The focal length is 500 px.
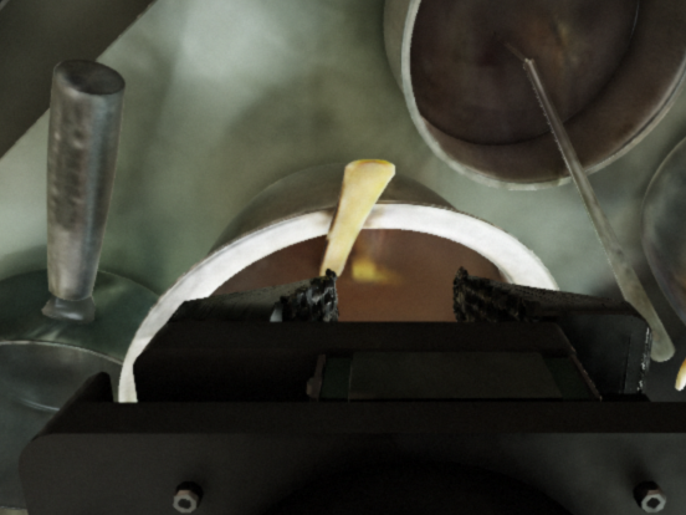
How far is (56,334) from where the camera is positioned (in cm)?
35.5

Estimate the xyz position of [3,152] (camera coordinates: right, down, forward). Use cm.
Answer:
(-75.7, -25.2, 117.3)

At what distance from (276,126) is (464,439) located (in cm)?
32.1

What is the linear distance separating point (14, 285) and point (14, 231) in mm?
39

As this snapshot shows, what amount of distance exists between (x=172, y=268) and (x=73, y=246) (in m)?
0.129

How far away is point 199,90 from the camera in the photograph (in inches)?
13.22

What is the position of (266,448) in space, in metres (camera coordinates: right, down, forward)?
(-0.009, 0.023, 0.068)

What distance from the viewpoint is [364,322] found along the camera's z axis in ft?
0.290

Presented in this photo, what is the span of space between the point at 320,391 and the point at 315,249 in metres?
0.243

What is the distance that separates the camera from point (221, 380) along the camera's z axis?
8.6 centimetres

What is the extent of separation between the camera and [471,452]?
0.218ft

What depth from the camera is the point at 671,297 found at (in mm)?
386

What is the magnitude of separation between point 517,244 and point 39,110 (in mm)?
1186

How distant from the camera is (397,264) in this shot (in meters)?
0.330

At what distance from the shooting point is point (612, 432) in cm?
6.4

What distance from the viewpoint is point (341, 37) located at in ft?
1.052

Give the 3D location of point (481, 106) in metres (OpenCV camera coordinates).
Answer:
(0.098, -0.107, 0.328)

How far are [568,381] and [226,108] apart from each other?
320 millimetres
